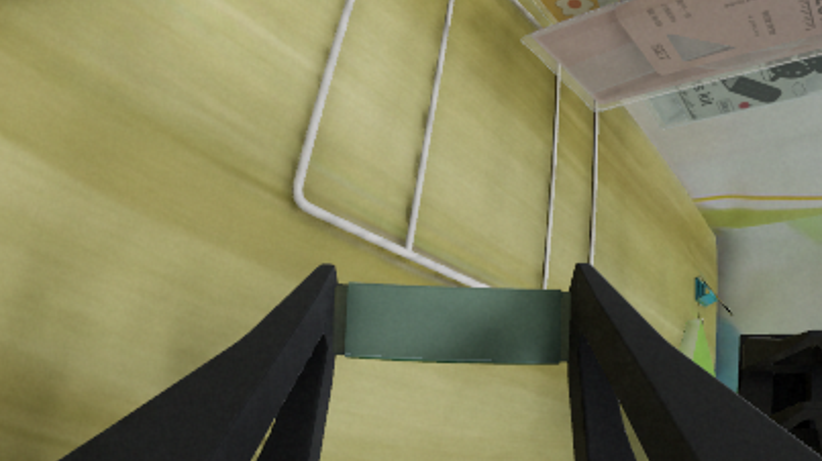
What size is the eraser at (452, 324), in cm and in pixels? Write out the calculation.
True size ~ 4.9 cm
Opposite edges: (332, 320), (568, 328)
Apparent size = sqrt((568 - 332)**2 + (328 - 320)**2) = 236 px
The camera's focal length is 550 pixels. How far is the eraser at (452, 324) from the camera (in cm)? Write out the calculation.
Depth = focal length * true size / apparent size = 550 * 4.9 / 236 = 11.4 cm
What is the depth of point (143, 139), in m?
0.172
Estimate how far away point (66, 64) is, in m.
0.152
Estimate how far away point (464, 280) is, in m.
0.279
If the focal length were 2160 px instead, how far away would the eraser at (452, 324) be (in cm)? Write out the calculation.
Depth = focal length * true size / apparent size = 2160 * 4.9 / 236 = 44.8 cm
